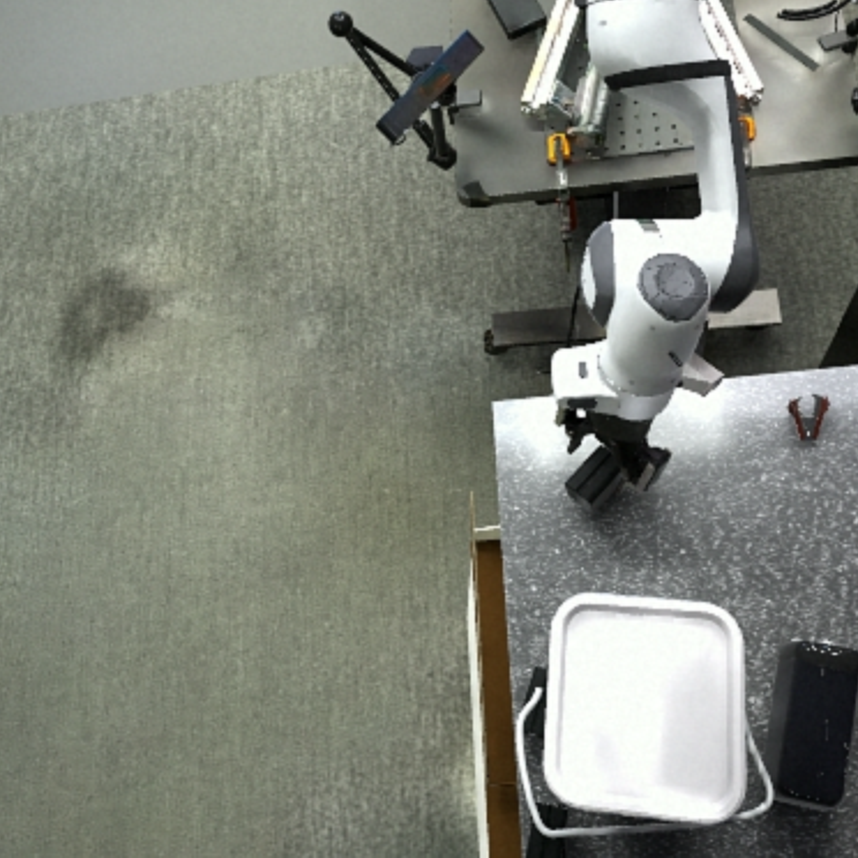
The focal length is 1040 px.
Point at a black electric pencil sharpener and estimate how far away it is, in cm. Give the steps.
Position in the image: (792, 736)
Edge pixels: (799, 804), (823, 641)
Size in the image = sqrt((823 - 799)**2 + (804 - 641)**2) = 165 px
Actual size ~ 16.9 cm
Distance = focal length * actual size / size in the image = 1040 * 16.9 / 165 = 106.5 cm
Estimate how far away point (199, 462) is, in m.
2.378
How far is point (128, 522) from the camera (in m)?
2.358
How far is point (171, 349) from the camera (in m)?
2.495
